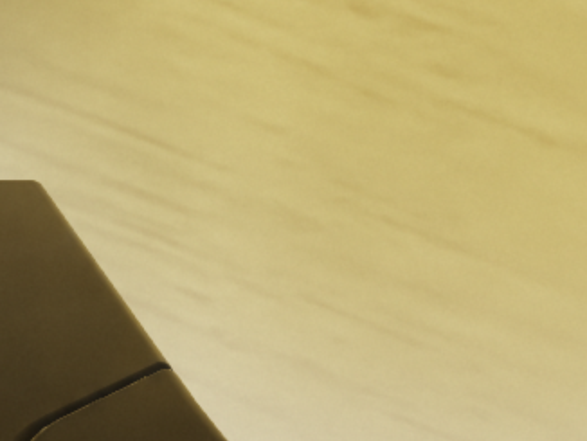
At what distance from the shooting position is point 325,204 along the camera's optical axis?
21.3 cm

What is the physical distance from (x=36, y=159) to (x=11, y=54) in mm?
15

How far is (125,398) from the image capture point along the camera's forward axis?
0.05 metres

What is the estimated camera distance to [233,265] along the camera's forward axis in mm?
214

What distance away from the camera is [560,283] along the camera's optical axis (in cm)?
21.8

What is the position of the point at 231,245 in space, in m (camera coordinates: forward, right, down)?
(0.213, -0.009, 0.004)

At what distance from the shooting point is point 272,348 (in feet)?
0.71

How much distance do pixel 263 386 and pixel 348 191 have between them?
0.03 metres

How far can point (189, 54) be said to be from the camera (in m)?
0.20

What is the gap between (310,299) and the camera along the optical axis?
8.52 inches

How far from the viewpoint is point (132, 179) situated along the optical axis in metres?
0.21

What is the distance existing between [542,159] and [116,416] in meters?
0.17

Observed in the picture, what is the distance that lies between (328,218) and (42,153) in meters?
0.04

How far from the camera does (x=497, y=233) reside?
216 millimetres

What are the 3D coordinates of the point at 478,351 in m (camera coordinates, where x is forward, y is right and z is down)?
(0.220, 0.027, 0.019)

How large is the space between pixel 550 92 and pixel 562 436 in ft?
0.17

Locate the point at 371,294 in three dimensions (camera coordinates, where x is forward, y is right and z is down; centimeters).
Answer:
(21.7, 1.1, 1.1)
